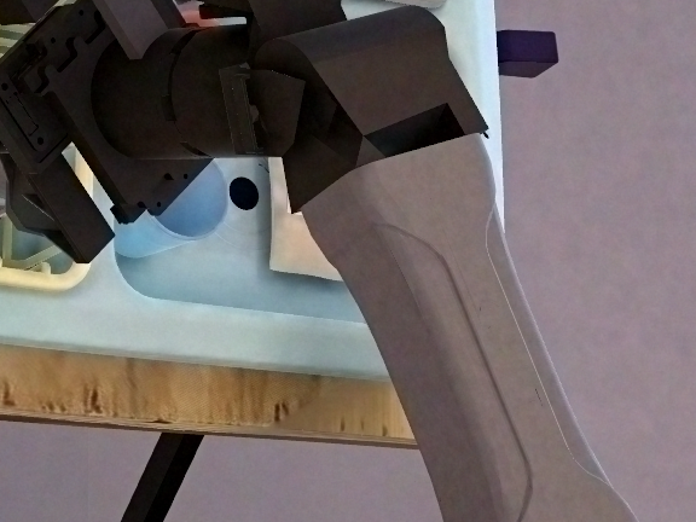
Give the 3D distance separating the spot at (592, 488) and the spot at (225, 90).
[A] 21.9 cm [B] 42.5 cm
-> [A] 21.9 cm
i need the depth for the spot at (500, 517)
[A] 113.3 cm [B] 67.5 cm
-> [A] 113.3 cm
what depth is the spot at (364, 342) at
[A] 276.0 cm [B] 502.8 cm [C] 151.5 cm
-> [C] 151.5 cm
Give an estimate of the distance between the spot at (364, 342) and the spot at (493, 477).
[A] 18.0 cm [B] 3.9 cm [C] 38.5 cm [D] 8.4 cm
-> [C] 38.5 cm
